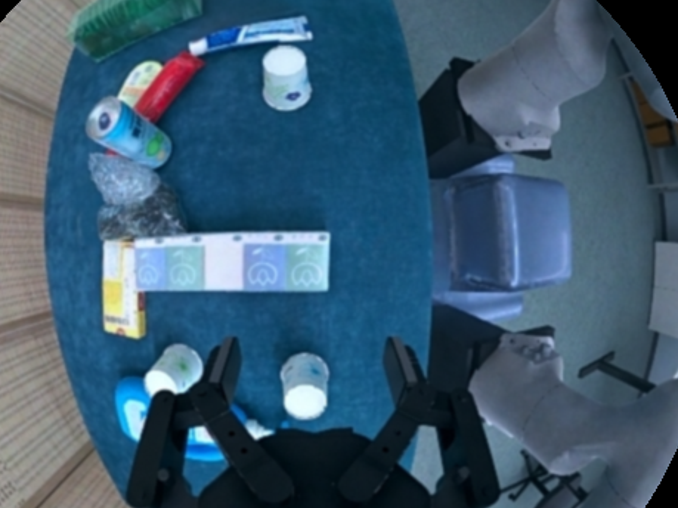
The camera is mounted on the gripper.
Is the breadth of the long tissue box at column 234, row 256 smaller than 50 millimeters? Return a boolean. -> False
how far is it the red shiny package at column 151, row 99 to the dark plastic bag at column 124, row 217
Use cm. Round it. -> 19
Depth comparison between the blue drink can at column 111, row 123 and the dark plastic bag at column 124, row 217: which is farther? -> dark plastic bag
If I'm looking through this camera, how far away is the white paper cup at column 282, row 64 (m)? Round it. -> 0.27
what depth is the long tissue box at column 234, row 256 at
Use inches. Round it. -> 13
